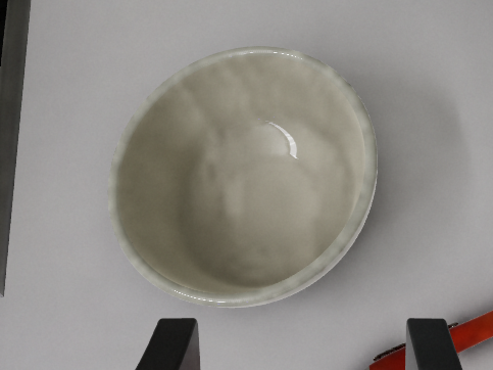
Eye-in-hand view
1. Could you work out how far sideways the hand needs to shift to line up with the spot at pixel (375, 162) (cm)?
2.6 centimetres right.
2. How far does the hand need to go straight ahead to be even with the cream bowl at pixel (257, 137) (cm)?
Approx. 25.6 centimetres.
3. Determine if the end effector, advanced 8 centimetres along its pointing direction, would still be short of the spot at pixel (375, 162). Yes or no?
Yes.
4. Tell me the sideways offset of the cream bowl relative to the end effector. (in cm)
3.4 centimetres left.
